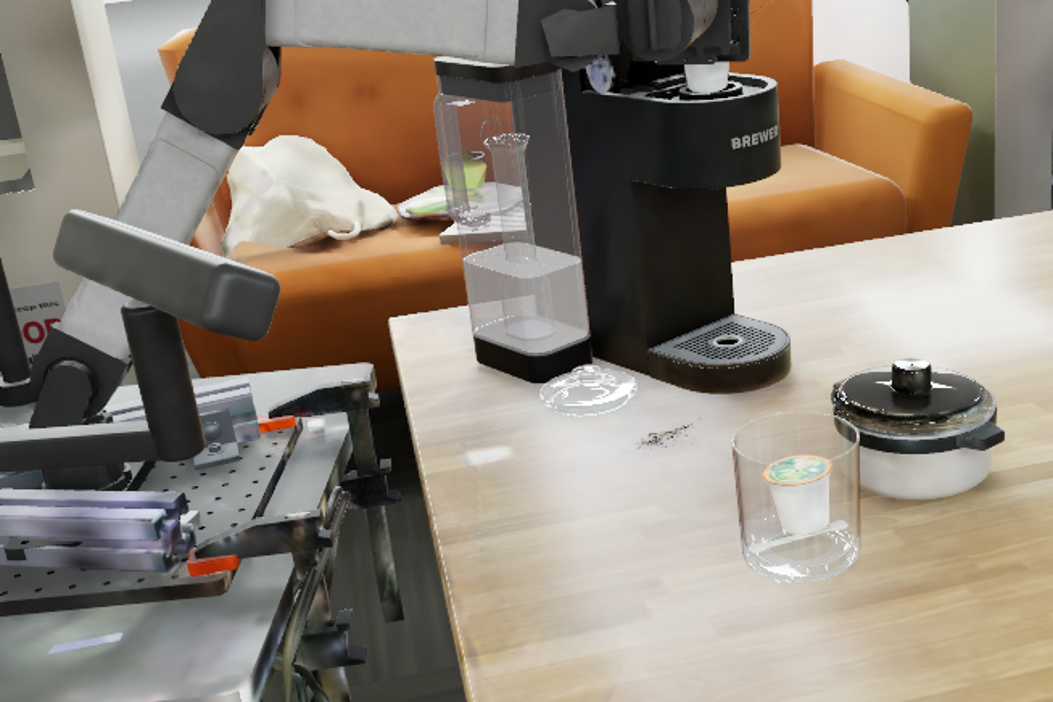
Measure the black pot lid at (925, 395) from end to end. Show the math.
Real size ≈ 12.3 cm
Edge pixels: (830, 395), (991, 395)
Size in pixels = 991 - 830 = 161 px
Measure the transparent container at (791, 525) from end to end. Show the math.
Real size ≈ 12.6 cm
Edge pixels: (795, 412), (795, 582)
Size in pixels = 582 - 412 = 170 px
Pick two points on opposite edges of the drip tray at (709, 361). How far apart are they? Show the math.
Real size ≈ 13.5 cm
Edge pixels: (649, 362), (790, 348)
Size in pixels = √((790 - 649)² + (362 - 348)²) = 142 px
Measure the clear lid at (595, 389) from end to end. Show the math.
Real size ≈ 9.3 cm
Edge pixels: (540, 389), (637, 389)
Size in pixels = 637 - 540 = 97 px
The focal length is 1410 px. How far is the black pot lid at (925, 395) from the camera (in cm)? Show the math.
Distance from the camera = focal length × real size / size in pixels = 1410 × 12.3 / 161 = 107.7 cm
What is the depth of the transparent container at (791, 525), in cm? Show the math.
Distance from the camera = focal length × real size / size in pixels = 1410 × 12.6 / 170 = 104.5 cm
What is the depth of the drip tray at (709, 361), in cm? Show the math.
Distance from the camera = focal length × real size / size in pixels = 1410 × 13.5 / 142 = 134.0 cm
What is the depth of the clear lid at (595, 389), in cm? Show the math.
Distance from the camera = focal length × real size / size in pixels = 1410 × 9.3 / 97 = 135.2 cm
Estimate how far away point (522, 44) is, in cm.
102.0
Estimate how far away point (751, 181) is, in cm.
123.3
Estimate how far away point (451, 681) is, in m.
2.214
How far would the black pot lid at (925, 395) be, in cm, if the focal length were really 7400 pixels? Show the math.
Distance from the camera = focal length × real size / size in pixels = 7400 × 12.3 / 161 = 565.3 cm
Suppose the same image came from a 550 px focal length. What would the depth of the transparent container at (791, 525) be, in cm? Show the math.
Distance from the camera = focal length × real size / size in pixels = 550 × 12.6 / 170 = 40.8 cm
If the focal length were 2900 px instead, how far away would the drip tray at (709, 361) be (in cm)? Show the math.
Distance from the camera = focal length × real size / size in pixels = 2900 × 13.5 / 142 = 275.7 cm
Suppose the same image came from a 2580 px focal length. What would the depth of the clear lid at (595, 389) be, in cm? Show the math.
Distance from the camera = focal length × real size / size in pixels = 2580 × 9.3 / 97 = 247.4 cm
